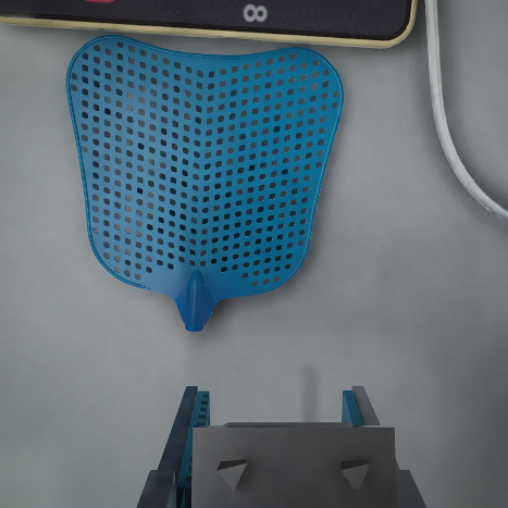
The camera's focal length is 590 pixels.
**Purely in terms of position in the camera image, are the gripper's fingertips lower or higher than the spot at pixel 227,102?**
lower

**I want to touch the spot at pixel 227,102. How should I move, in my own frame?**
left: 17 mm, then up: 93 mm, then forward: 70 mm

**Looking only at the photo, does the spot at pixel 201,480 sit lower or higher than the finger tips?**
lower

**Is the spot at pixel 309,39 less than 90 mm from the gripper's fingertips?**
no

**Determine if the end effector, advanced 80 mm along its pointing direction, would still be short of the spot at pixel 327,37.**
no

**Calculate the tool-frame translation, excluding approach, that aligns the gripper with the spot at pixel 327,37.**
right: 20 mm, then up: 117 mm

